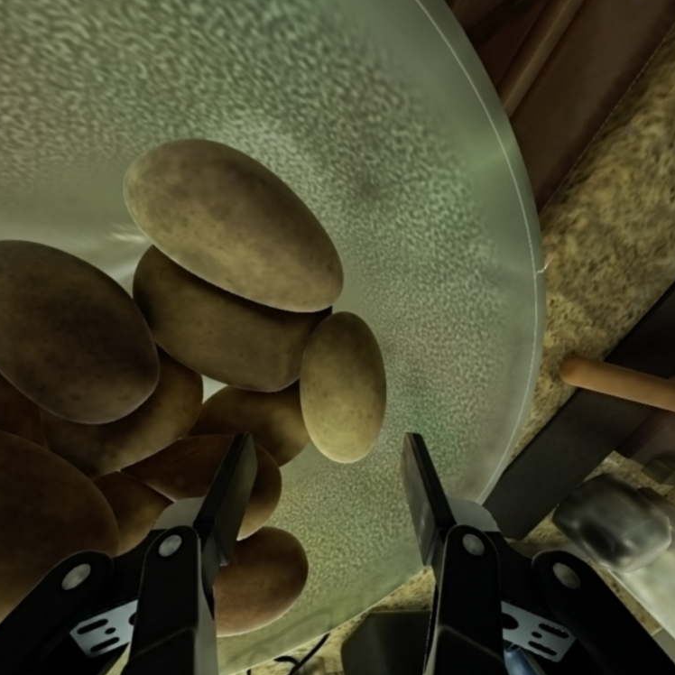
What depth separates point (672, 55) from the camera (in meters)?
0.189

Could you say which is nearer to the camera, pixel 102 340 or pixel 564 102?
pixel 102 340

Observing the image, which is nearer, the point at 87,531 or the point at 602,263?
the point at 87,531

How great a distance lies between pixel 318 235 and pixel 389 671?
1.657 ft

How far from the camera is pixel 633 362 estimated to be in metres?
0.284

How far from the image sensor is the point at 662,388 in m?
0.240

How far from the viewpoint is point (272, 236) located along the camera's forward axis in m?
0.090

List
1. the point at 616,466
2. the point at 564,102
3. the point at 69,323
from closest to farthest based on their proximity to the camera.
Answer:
1. the point at 69,323
2. the point at 564,102
3. the point at 616,466

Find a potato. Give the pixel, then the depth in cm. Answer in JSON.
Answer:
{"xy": [340, 351], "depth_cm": 12.2}

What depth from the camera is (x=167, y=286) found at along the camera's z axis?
107 mm

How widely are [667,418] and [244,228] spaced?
1.664 ft

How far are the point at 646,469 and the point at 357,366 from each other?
49.1cm

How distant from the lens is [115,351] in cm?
8.9

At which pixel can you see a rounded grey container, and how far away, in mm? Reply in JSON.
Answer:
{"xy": [598, 511], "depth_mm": 360}

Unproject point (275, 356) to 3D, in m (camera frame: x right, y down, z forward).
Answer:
(-0.031, 0.009, 0.132)

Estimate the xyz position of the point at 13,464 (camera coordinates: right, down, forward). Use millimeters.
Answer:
(-96, 37, 80)

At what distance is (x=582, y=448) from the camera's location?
0.331m

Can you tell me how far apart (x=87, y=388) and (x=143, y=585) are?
0.059m

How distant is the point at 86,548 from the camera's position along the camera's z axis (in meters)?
0.087
